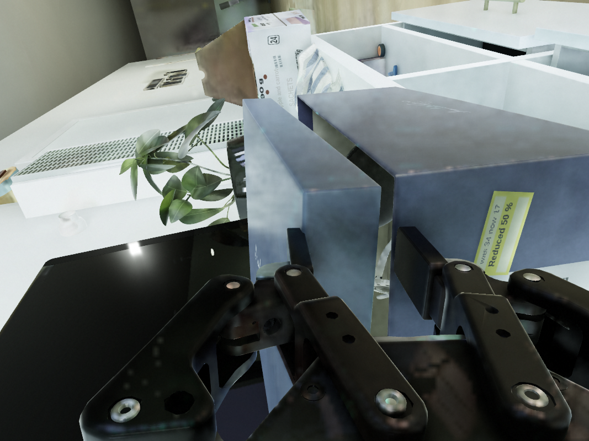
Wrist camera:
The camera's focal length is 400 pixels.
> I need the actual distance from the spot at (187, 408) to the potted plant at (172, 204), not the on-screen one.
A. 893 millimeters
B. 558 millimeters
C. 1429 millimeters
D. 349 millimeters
A.
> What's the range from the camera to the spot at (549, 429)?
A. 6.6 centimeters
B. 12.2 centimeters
A.
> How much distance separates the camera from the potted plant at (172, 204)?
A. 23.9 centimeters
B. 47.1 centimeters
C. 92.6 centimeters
C.
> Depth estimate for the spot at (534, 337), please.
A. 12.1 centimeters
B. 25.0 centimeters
A.
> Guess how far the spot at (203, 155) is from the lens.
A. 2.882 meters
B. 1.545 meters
B.
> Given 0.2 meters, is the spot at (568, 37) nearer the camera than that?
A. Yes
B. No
B.
